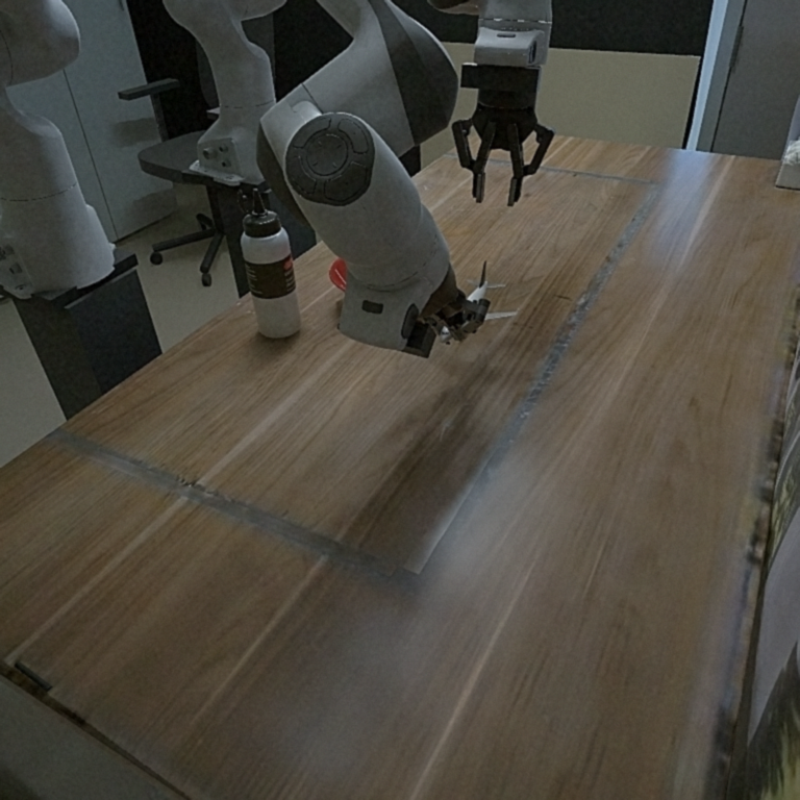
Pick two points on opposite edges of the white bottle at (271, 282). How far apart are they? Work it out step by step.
Physical size: about 6.0 cm
Edge pixels: (249, 287), (294, 278)
Size in pixels = sqrt((294 - 249)^2 + (287 - 278)^2) = 46 px
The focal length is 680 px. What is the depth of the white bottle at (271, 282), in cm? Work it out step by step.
Depth = focal length * physical size / size in pixels = 680 * 6.0 / 46 = 88.7 cm
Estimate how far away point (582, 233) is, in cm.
115.3
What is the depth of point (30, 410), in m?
2.28
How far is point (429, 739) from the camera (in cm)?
49.7
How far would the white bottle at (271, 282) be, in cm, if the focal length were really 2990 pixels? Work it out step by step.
Depth = focal length * physical size / size in pixels = 2990 * 6.0 / 46 = 390.0 cm
